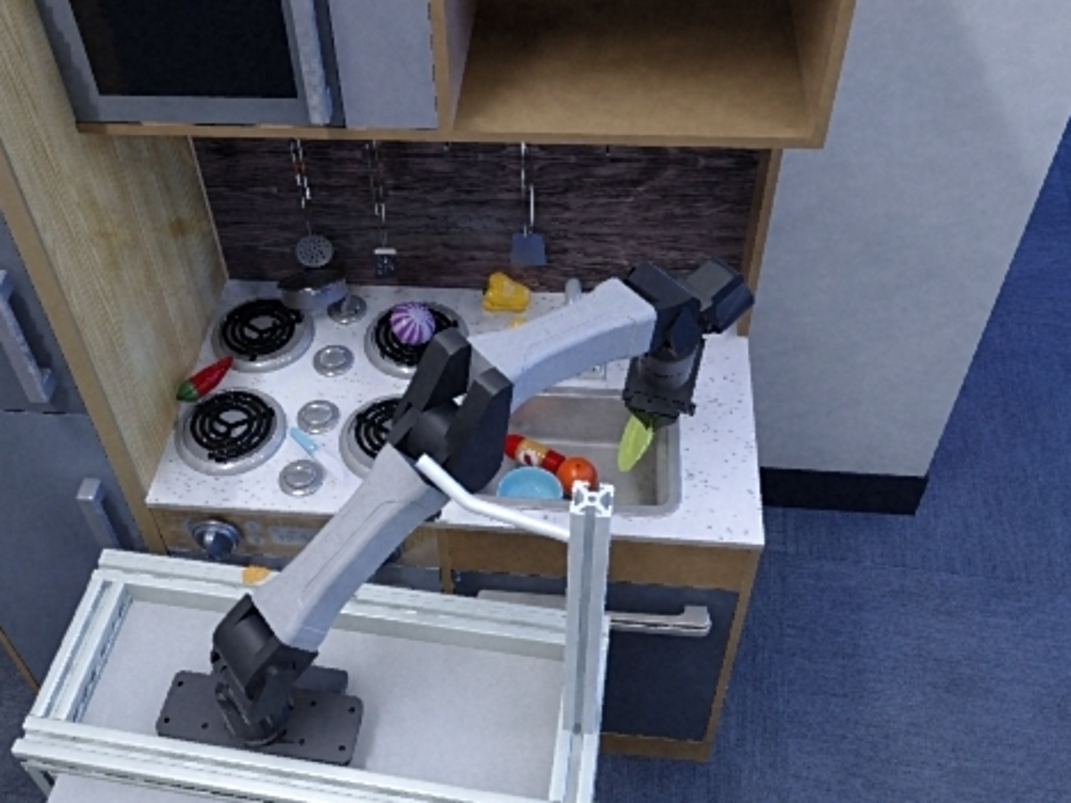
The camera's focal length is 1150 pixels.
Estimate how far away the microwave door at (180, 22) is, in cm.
107.4
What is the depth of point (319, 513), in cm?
132.6
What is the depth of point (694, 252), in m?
1.470
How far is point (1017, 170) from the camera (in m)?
1.421
